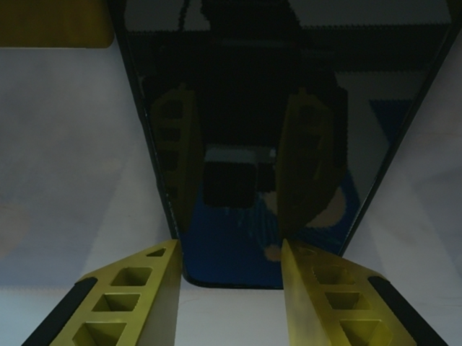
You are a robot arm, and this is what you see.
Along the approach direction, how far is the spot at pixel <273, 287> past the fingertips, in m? About 0.008m along the axis.
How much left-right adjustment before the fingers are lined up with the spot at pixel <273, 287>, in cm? Maybe 2.2cm right.
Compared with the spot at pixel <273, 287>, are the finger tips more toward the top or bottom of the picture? The finger tips are closer to the top edge than the spot at pixel <273, 287>.
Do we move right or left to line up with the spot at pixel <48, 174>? Pretty sure it's left.
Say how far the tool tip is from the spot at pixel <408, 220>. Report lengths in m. The fingertips are 0.076m from the spot at pixel <408, 220>.
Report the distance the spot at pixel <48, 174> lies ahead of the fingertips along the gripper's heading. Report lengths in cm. 0.9cm along the approach axis.
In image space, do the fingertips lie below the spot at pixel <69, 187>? Yes.
